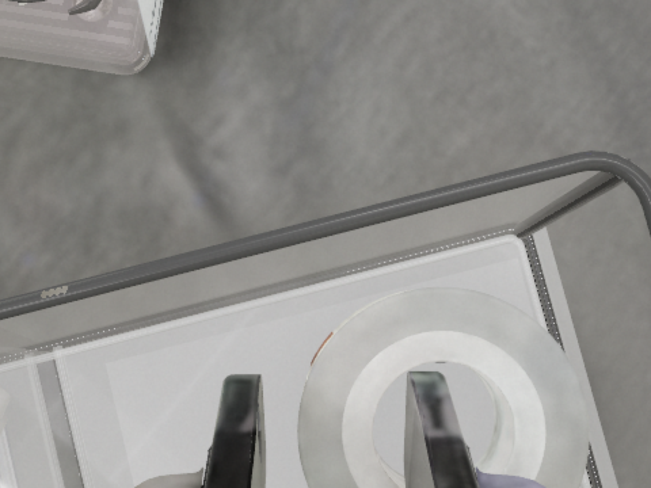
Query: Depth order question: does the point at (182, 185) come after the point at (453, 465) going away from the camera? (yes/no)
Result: Yes
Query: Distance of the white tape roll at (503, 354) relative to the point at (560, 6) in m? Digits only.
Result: 0.079
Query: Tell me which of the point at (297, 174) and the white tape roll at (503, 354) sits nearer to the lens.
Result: white tape roll at (503, 354)
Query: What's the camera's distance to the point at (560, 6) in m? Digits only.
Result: 0.182
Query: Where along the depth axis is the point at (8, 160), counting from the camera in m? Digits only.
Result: 0.179
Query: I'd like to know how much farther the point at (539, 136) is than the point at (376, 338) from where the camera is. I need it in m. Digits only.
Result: 0.025
